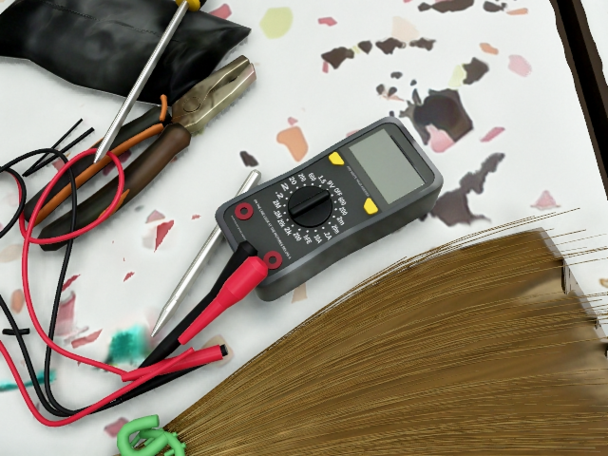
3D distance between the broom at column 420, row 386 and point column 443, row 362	0.020 metres.
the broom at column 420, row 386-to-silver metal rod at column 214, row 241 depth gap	0.047 metres.
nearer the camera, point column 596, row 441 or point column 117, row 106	Point column 596, row 441.
